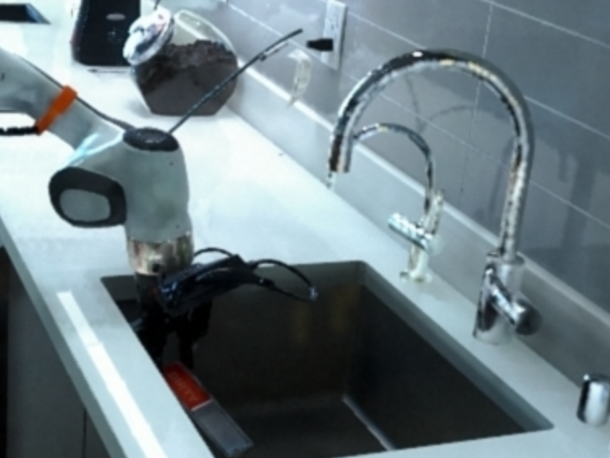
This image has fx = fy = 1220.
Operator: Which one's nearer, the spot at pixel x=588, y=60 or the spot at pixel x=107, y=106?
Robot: The spot at pixel x=588, y=60
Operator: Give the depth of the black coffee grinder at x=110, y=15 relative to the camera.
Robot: Approx. 2.80 metres
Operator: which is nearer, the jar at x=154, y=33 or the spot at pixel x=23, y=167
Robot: The spot at pixel x=23, y=167
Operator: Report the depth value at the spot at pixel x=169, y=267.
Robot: Approx. 1.57 metres
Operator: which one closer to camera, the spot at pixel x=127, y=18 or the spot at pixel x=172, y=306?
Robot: The spot at pixel x=172, y=306
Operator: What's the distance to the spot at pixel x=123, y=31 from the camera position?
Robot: Approx. 2.83 metres
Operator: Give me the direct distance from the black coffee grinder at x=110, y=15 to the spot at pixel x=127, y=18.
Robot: Approx. 0.04 metres
